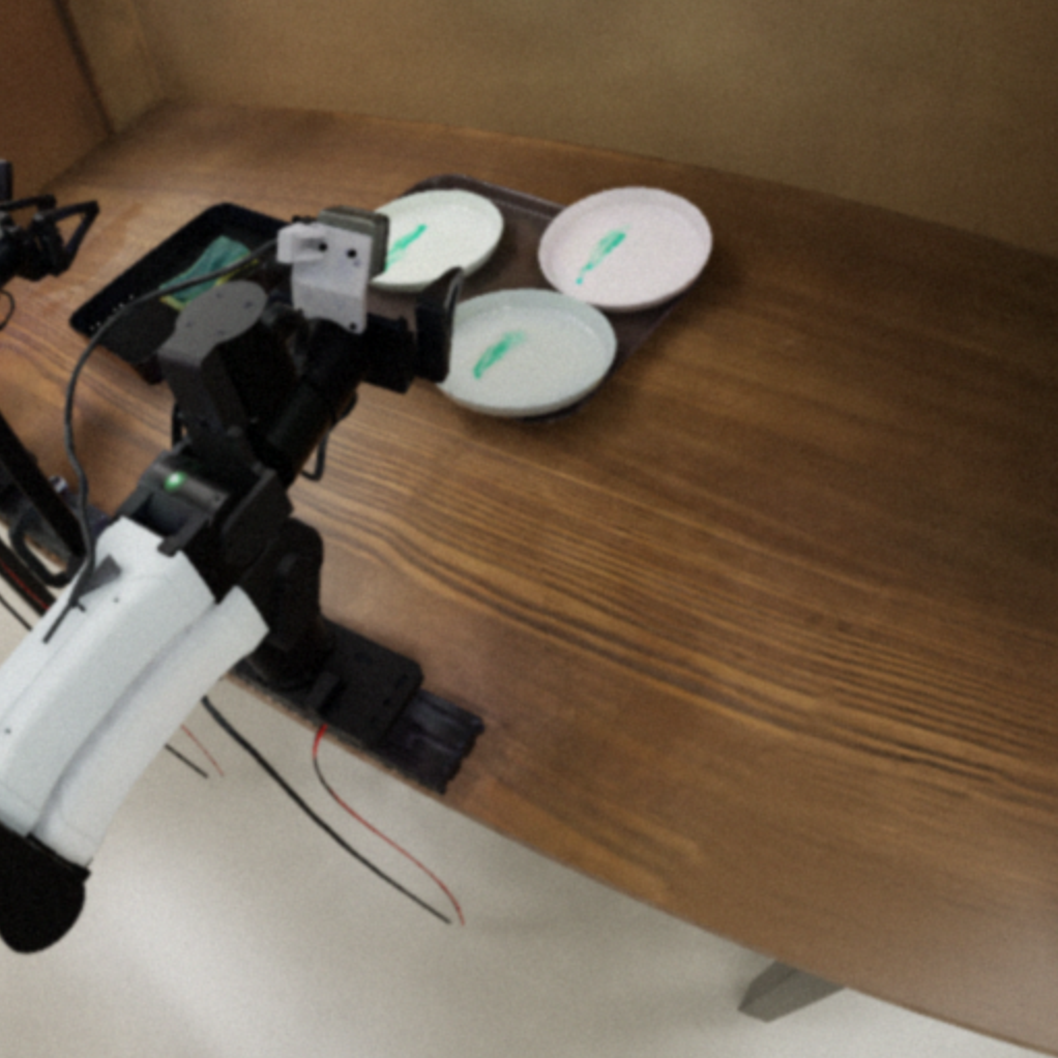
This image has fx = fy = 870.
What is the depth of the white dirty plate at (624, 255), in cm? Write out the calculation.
Physical size ≈ 18.3 cm
Edges: (538, 250), (709, 250)
Size in the image = 709 - 538 = 171 px
Distance from the camera = focal length × physical size / size in the image = 870 × 18.3 / 171 = 93.1 cm
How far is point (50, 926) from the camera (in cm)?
40.1
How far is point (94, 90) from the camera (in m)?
1.344
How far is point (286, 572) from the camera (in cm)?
52.6
